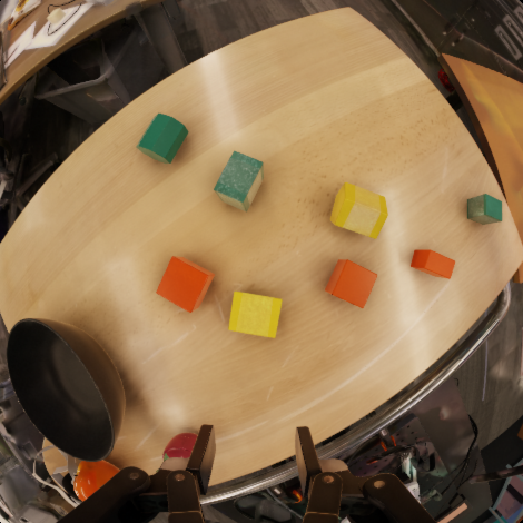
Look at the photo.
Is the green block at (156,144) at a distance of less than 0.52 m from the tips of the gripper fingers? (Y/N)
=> Y.
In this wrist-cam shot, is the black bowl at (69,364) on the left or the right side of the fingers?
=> Left.
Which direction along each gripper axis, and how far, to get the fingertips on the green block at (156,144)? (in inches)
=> Left by 3.5 in; up by 7.9 in; forward by 3.2 in.
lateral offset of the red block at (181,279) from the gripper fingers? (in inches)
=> Left by 2.5 in.
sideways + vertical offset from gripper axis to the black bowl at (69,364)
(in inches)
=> Left by 9.2 in; down by 1.3 in.
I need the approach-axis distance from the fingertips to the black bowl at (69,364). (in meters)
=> 0.112 m.
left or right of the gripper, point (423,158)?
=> Right.
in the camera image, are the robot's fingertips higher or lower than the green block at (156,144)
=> Lower.
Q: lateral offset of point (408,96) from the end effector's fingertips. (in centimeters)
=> Right by 18.2 cm.
